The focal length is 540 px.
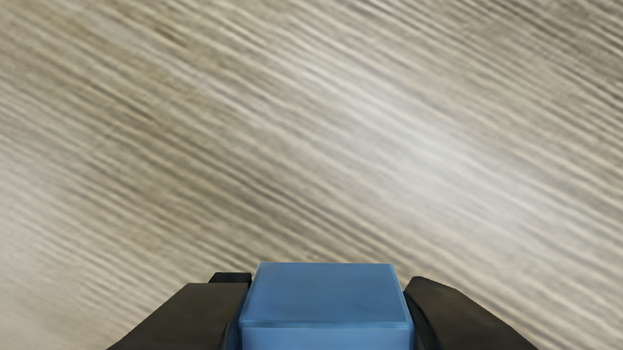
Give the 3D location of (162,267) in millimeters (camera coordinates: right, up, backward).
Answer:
(-51, -32, -183)

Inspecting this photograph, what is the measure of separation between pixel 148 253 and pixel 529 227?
127mm

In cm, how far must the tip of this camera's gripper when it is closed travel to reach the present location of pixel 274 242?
7.0

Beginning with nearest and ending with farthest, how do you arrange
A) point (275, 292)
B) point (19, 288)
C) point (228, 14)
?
point (275, 292)
point (228, 14)
point (19, 288)

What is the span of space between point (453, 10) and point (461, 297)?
9.7cm

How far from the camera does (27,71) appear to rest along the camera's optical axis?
17.1cm

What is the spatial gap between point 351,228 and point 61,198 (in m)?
0.098

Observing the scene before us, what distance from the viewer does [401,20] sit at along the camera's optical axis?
16.3 cm

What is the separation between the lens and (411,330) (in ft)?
0.292

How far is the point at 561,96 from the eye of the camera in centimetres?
16.5

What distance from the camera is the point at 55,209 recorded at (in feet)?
0.592

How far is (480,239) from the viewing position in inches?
6.92

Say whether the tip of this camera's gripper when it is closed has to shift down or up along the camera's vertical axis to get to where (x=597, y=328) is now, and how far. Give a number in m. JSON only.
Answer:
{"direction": "down", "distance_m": 0.019}

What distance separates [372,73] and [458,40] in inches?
1.09

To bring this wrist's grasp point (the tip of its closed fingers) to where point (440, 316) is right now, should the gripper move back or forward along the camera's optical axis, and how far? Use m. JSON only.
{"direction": "back", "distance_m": 0.022}

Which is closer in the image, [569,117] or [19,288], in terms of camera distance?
[569,117]

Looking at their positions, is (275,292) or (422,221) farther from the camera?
(422,221)

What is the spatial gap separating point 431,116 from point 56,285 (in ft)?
0.458

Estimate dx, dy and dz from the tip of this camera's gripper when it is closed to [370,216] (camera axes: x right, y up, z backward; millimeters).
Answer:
(17, 19, -65)

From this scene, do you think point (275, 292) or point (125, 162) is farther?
point (125, 162)

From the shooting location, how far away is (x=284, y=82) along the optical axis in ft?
0.552

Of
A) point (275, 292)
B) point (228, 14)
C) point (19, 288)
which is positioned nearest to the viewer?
point (275, 292)

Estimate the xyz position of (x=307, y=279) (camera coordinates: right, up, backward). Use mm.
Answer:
(-1, -21, -108)

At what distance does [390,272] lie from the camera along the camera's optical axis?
0.111 metres

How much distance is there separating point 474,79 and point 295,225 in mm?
73

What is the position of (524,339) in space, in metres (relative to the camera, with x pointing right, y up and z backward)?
(0.032, -0.025, -0.081)

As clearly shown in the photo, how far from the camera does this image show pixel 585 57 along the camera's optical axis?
0.163 m
